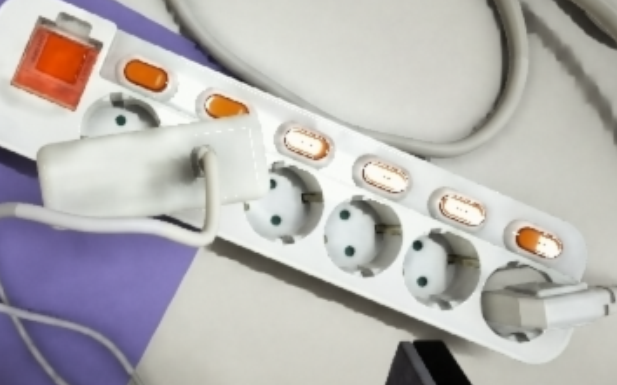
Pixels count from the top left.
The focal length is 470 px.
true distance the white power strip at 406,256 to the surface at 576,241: 0.082 m
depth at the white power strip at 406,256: 0.271 m
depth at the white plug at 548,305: 0.249 m
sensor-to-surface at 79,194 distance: 0.130 m
